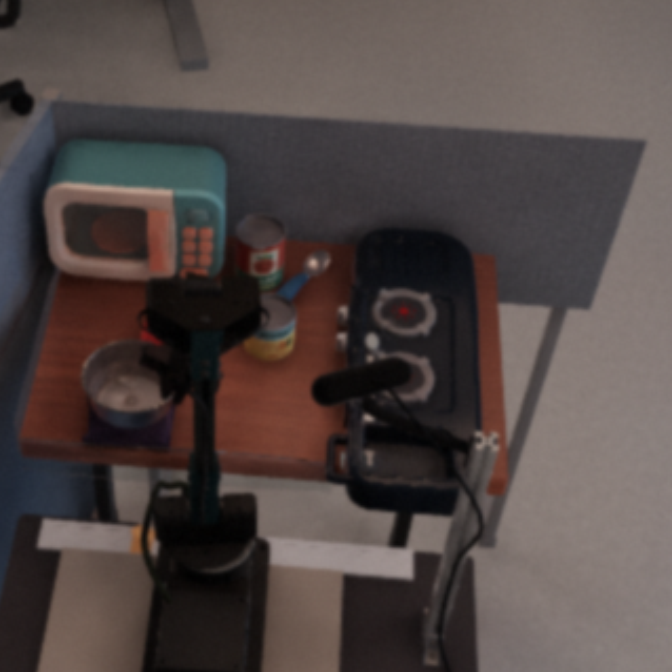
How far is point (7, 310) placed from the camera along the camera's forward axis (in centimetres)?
166.4

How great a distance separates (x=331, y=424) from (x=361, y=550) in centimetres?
18.8

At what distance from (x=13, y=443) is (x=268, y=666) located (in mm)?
638

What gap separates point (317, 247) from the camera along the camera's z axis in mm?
1802

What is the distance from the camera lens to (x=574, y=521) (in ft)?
7.887

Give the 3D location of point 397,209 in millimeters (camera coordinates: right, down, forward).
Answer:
(81, -169, 1775)

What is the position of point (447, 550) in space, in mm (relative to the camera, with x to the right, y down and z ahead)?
(109, 211, 1252)

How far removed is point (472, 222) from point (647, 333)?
109.2 centimetres

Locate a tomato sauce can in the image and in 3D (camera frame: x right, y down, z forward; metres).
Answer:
[268, 232], at (-0.091, -0.134, 1.704)

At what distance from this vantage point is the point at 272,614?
1.379 m

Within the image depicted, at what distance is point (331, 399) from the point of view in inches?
44.56

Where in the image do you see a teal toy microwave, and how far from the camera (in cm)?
(116,207), 164.5 cm

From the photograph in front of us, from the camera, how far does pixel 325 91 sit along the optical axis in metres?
3.270

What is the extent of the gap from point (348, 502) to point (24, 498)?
705mm

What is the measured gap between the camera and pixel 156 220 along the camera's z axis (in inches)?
64.38

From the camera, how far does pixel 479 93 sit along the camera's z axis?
10.851ft
